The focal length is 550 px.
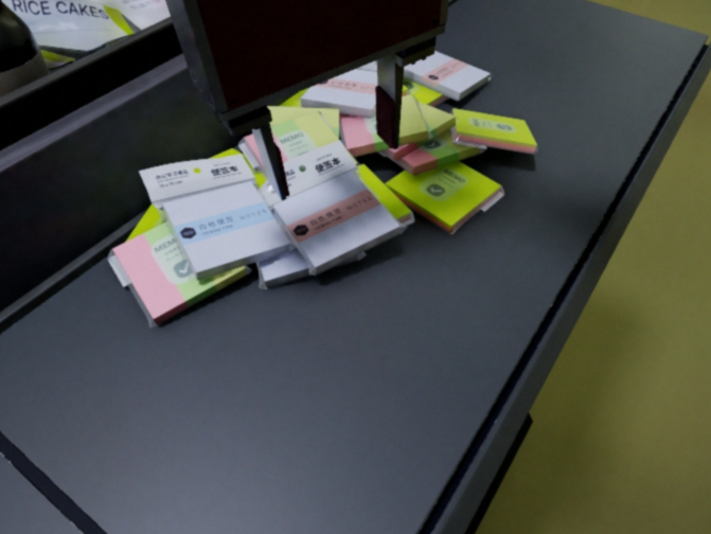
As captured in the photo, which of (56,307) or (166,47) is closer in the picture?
(56,307)

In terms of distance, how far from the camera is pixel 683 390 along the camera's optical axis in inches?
68.10

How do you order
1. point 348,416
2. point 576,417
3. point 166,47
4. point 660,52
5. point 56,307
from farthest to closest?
point 576,417 > point 660,52 > point 166,47 > point 56,307 > point 348,416

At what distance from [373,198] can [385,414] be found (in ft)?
0.59

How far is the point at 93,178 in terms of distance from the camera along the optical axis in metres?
0.43

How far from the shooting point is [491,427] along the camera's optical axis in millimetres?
385

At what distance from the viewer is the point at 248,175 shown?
48.0 centimetres

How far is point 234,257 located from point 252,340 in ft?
0.21

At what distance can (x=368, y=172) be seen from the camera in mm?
522

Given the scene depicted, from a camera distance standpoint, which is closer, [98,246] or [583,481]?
[98,246]

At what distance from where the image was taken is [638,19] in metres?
0.78

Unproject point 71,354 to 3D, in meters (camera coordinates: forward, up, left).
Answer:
(0.391, -0.063, 0.204)

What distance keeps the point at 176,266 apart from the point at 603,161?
1.407 ft

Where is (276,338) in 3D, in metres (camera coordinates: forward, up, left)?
(0.409, -0.053, 0.059)

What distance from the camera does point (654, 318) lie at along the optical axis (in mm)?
1908

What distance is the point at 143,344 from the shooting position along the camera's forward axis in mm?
399

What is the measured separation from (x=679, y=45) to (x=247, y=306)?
0.68 meters
